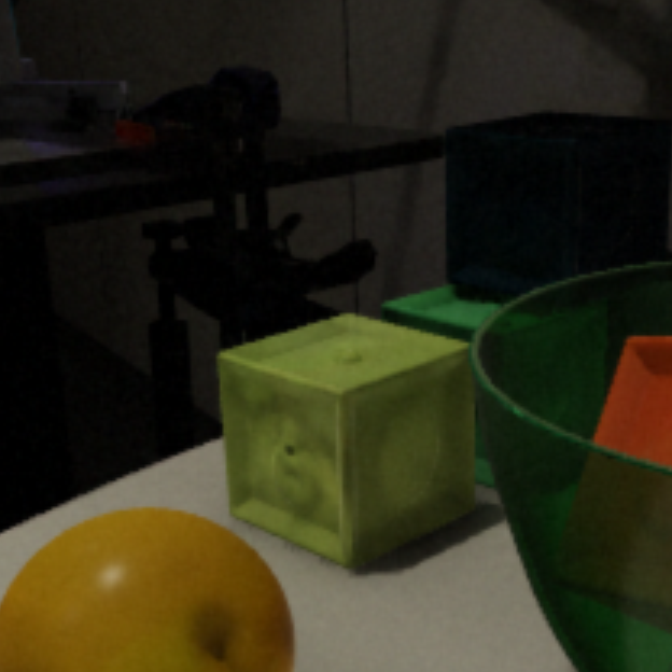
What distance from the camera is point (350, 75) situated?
185.8cm

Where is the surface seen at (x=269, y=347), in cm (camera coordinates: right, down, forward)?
(-1.9, 0.4, 36.1)

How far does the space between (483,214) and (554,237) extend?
2.9 centimetres

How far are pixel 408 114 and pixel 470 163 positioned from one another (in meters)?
1.365

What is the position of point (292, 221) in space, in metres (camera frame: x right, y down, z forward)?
(-0.023, -0.064, 0.679)

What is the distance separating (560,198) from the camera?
374mm

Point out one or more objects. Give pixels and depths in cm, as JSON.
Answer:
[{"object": "light green cube", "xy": [344, 463], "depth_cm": 32.1}]

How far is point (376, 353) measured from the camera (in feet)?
1.170

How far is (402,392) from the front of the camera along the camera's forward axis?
1.103ft

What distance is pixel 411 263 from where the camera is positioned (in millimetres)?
1799

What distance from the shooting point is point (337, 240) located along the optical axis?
1984mm

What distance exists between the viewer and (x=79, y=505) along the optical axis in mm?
383

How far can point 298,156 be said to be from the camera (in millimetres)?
733
